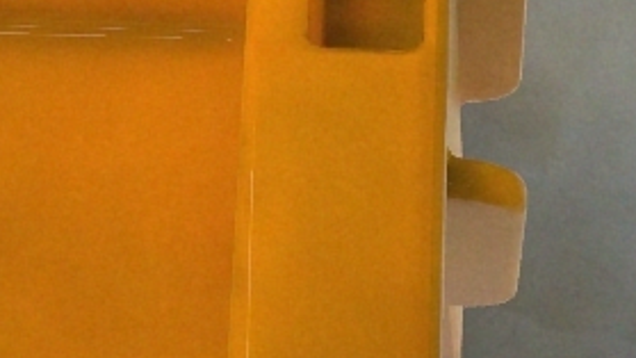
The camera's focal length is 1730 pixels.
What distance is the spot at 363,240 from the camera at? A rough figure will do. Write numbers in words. eight centimetres
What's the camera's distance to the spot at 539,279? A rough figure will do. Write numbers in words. twenty-six centimetres
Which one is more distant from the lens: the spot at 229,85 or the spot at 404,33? the spot at 229,85
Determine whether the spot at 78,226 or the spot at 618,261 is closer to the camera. the spot at 78,226
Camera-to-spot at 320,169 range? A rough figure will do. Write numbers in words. eight centimetres
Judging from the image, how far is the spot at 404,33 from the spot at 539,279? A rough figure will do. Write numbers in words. eighteen centimetres
